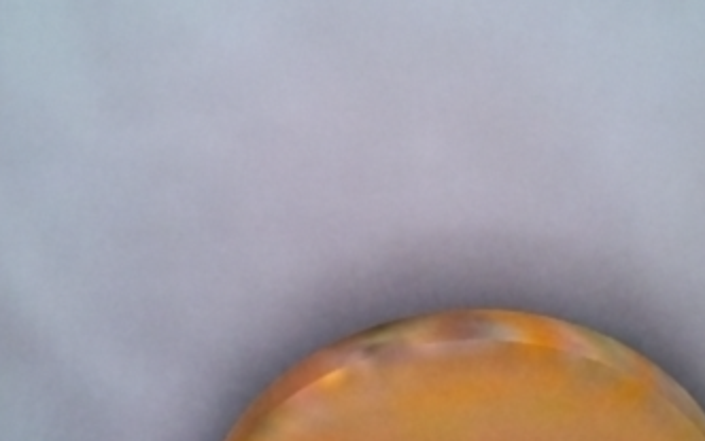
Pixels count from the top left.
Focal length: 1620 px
- What's the distance to the spot at pixel <272, 213> from the camera position? Report lengths in centimeters.
= 24.5
- What's the camera depth reading for the spot at pixel <387, 272>? Report lengths in centimeters.
= 24.7
- Is the spot at pixel <7, 215> nearer than 40 cm to the camera or not?
= Yes.
- what is distance of the spot at pixel <506, 71> to the camera
Report lengths in centimeters.
= 23.7
